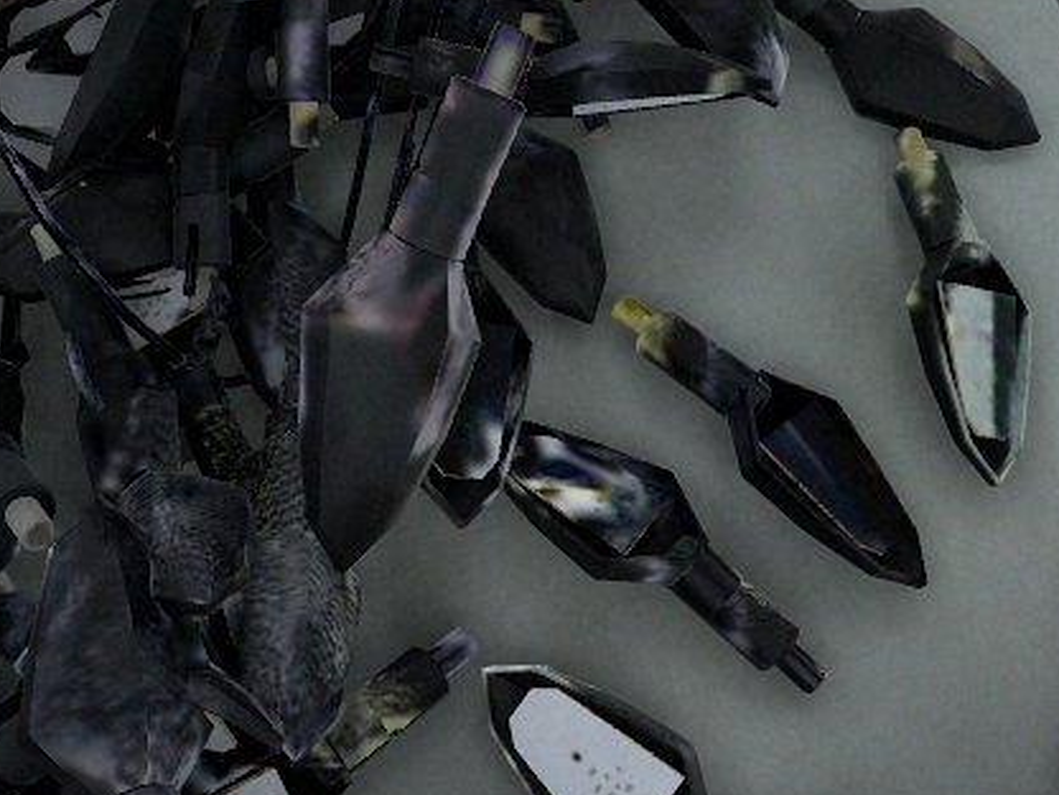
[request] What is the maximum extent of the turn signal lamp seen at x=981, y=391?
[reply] 11.8 cm
